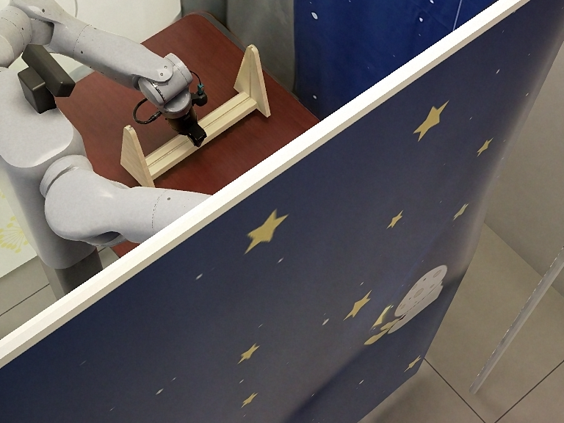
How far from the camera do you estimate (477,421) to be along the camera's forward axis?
2546mm

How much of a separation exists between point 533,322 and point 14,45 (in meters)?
1.810

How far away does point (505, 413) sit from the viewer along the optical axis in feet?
8.400

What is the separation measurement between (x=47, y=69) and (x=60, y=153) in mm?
139

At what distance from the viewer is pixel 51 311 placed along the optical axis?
782mm

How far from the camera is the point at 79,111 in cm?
215.5

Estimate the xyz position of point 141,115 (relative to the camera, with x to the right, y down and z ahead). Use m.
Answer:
(-0.352, -0.240, 2.156)

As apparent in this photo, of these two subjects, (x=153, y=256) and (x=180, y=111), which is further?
(x=180, y=111)

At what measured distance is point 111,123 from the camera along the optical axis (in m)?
2.141

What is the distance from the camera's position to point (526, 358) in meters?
2.654

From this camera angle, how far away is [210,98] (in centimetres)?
219.3

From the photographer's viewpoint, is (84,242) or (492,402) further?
(492,402)

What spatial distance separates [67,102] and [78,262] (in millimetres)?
539

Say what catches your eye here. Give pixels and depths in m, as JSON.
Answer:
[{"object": "light wooden stand", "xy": [250, 73], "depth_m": 2.058}]

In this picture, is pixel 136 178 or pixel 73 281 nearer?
pixel 73 281

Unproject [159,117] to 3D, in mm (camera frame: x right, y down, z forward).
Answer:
(-306, -234, 2155)

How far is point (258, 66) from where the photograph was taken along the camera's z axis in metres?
2.014

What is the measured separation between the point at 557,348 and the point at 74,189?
181.7 centimetres
